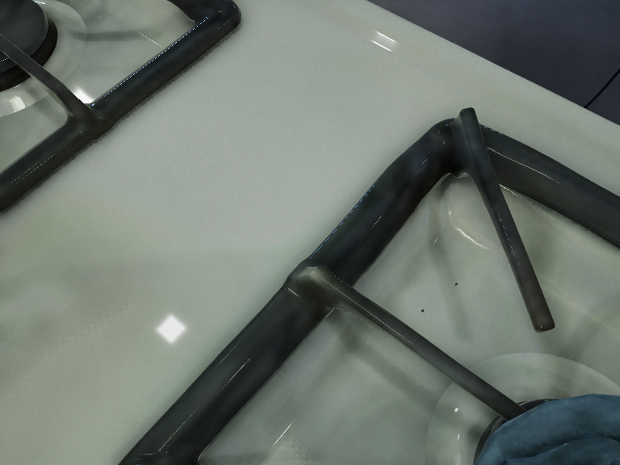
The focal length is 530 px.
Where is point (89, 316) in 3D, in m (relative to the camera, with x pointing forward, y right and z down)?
(0.235, -0.097, 0.037)

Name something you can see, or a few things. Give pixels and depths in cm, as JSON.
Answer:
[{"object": "stove grate", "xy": [274, 333], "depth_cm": 21.9}]

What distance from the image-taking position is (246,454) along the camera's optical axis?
0.224 metres

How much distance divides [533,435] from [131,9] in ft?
1.162

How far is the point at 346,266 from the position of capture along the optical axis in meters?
0.234

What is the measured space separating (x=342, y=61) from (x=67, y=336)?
20.1 cm

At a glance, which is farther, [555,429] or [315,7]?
[315,7]

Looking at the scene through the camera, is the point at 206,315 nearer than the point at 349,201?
Yes

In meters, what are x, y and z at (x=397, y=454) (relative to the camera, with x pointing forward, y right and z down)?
(0.224, 0.037, 0.093)

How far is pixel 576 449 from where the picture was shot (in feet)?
0.432

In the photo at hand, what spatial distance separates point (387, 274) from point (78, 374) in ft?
0.471

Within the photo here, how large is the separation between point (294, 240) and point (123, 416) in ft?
0.338

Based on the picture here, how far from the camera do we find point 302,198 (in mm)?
260

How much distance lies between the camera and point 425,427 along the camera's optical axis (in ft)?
0.749

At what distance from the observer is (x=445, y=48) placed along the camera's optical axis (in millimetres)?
295

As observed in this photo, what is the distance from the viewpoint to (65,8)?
37.3 cm

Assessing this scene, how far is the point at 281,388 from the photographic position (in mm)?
229

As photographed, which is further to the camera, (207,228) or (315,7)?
(315,7)
